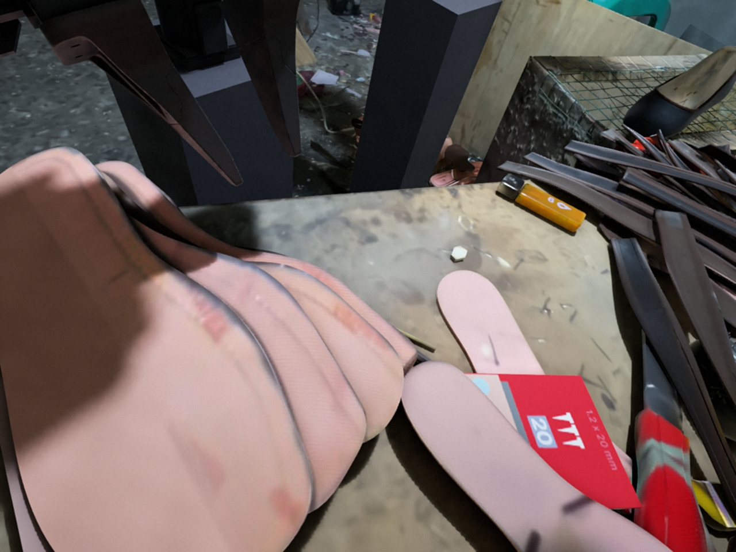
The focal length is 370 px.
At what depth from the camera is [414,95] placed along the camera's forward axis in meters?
0.689

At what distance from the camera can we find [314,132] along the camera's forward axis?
47.30 inches

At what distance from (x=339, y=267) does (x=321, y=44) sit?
5.364 ft

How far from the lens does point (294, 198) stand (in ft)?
0.937

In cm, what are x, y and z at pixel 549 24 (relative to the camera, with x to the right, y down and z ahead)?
(42.4, -58.6, 86.3)

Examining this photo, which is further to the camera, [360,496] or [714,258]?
[714,258]

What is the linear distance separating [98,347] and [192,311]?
0.139 feet

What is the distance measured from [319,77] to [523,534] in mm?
1513

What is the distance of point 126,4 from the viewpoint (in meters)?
0.113

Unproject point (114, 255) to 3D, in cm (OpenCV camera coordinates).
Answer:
(-12.8, -1.1, 18.7)

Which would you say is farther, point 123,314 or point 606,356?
point 606,356

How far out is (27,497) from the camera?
14.2 centimetres

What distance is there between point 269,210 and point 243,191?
0.216 meters

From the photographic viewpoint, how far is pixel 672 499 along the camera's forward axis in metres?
0.186

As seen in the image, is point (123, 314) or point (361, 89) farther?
point (361, 89)

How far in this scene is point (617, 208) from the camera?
0.331 metres

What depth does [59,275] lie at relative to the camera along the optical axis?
0.601ft
